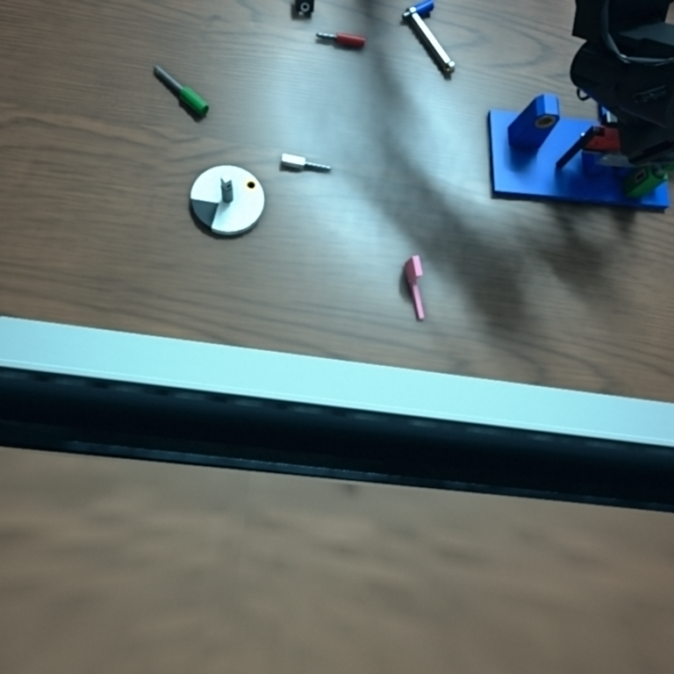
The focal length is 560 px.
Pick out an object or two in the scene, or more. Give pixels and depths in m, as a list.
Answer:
- blue-handled silver bar (421, 10): 0.770 m
- pink block (412, 264): 0.660 m
- blue base plate (547, 150): 0.749 m
- white disc (227, 198): 0.652 m
- green cylinder (194, 99): 0.683 m

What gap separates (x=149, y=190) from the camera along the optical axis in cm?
66.4

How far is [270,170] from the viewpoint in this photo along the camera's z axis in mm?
693

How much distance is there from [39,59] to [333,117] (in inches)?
14.33

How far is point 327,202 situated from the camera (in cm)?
69.5

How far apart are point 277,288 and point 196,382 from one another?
0.422 meters

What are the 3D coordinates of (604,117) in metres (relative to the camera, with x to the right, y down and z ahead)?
(0.336, -0.277, 0.703)

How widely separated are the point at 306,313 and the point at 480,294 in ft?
0.719

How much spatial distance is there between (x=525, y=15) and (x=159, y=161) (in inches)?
22.35

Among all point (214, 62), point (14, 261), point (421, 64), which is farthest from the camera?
point (421, 64)

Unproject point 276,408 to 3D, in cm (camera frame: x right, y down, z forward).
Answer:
(-2.7, 3.2, 24.7)

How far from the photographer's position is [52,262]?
0.626m

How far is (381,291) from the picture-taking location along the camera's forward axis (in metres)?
0.677

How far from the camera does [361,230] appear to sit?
0.692 m

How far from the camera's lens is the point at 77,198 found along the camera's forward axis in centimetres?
64.8

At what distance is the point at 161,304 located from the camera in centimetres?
63.3

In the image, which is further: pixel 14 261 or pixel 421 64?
pixel 421 64

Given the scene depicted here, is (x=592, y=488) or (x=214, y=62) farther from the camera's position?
(x=592, y=488)
